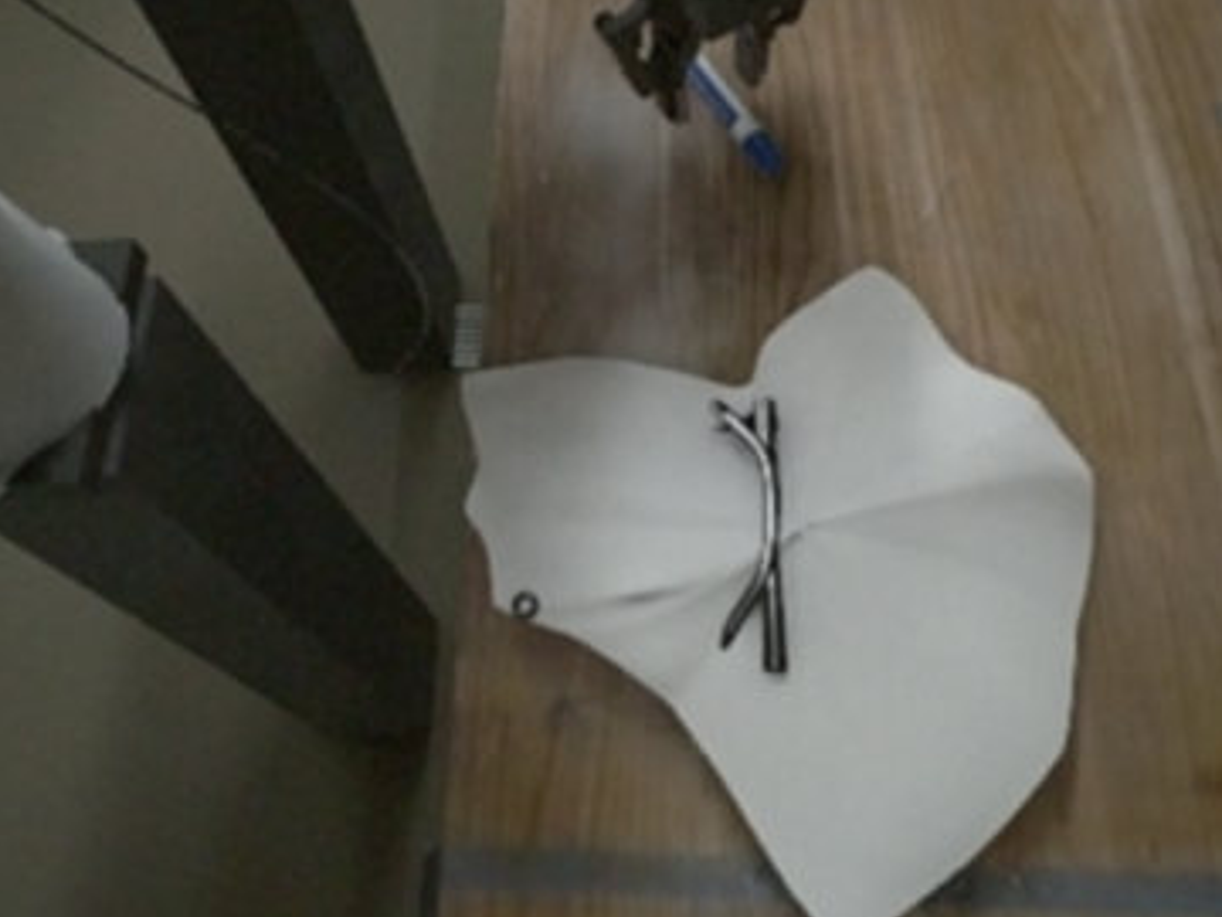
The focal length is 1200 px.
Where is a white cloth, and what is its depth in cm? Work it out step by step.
Location: (958, 551)
Opposite edges: (623, 360), (1042, 779)
Apparent size = sqrt((1042 - 623)^2 + (779 - 360)^2) = 593 px
Physical size ≈ 29.4 cm
Distance = focal length * physical size / apparent size = 1200 * 29.4 / 593 = 59.5 cm
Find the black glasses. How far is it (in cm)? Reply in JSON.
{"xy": [758, 419], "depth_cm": 62.6}
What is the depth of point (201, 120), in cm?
202.4
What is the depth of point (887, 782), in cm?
53.6
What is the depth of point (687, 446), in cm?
63.7
